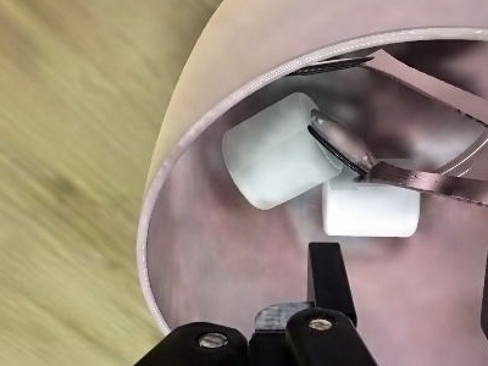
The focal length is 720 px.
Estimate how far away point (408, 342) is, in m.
0.223
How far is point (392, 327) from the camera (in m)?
0.228
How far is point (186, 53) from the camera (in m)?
0.232
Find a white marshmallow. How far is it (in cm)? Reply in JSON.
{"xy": [267, 155], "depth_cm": 21.4}
